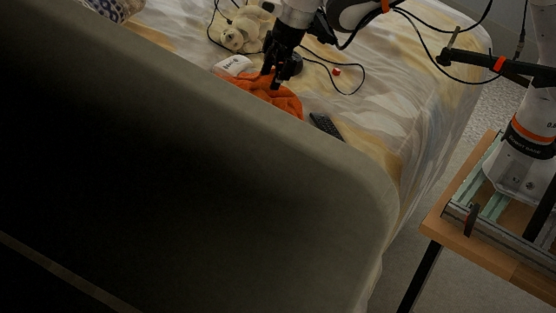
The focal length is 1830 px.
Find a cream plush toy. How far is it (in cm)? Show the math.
Pixel: (251, 34)
Edges: (233, 20), (260, 40)
Size in pixels = √((260 − 233)² + (40 − 20)²) = 34 px
Real size ≈ 9.4 cm
Depth = focal length × real size ÷ size in pixels = 1830 × 9.4 ÷ 34 = 505.9 cm
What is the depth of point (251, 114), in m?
3.300
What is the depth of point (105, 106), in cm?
343.4
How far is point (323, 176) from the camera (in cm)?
329.3
